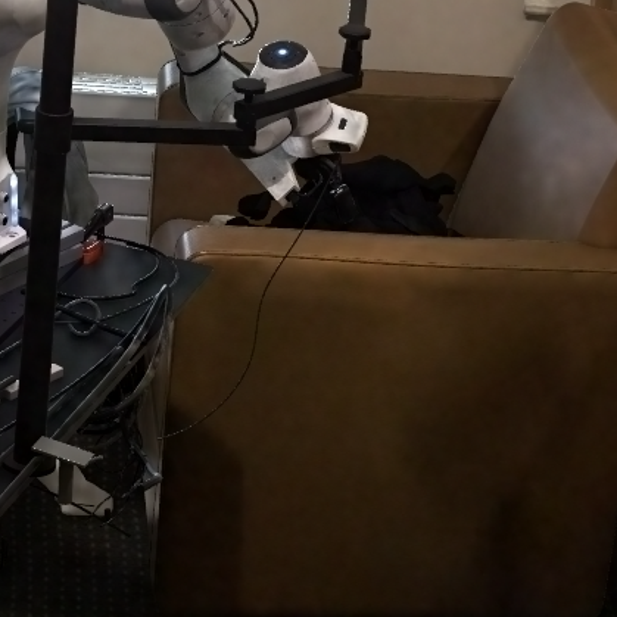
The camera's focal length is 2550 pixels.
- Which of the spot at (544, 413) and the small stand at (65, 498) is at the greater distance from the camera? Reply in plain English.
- The spot at (544, 413) is further.
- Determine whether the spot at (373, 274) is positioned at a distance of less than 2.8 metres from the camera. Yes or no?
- No.
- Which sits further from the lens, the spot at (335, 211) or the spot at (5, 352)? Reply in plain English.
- I think the spot at (335, 211).
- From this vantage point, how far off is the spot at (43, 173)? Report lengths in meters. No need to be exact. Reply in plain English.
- About 2.7 metres.
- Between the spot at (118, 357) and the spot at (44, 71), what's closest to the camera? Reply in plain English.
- The spot at (44, 71) is nearer the lens.
